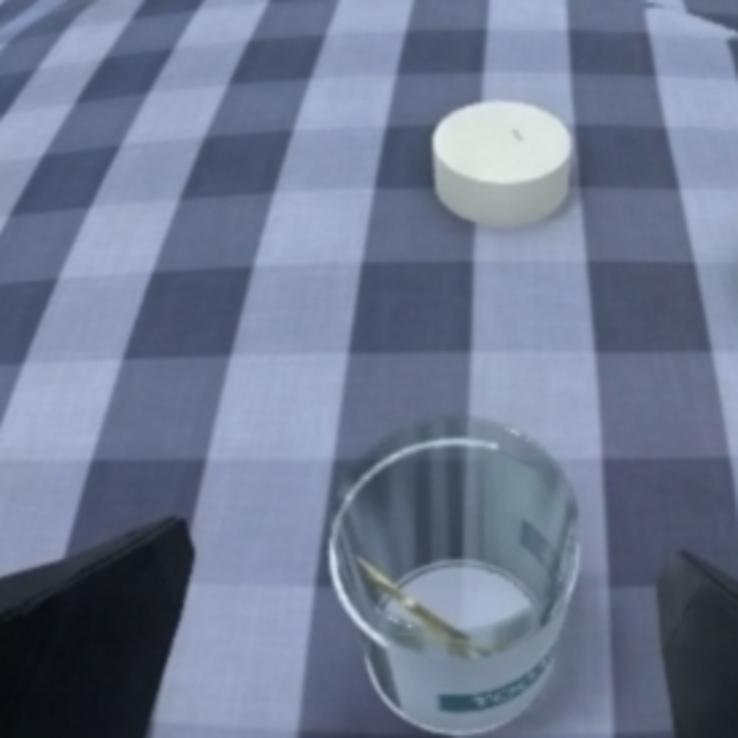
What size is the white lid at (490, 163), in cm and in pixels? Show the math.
Real size ≈ 4.7 cm
Edges: (435, 163), (569, 163)
Size in pixels = 569 − 435 = 134 px
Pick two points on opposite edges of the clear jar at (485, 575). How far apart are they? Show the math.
Real size ≈ 4.6 cm
Edges: (332, 575), (575, 575)
Size in pixels = 575 − 332 = 243 px
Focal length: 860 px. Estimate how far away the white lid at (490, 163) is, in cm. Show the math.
Distance = focal length × real size / size in pixels = 860 × 4.7 / 134 = 30.2 cm
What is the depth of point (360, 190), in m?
0.316
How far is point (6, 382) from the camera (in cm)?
27.3
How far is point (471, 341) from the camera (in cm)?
27.1
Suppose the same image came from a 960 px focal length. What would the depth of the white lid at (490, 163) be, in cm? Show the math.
Distance = focal length × real size / size in pixels = 960 × 4.7 / 134 = 33.7 cm
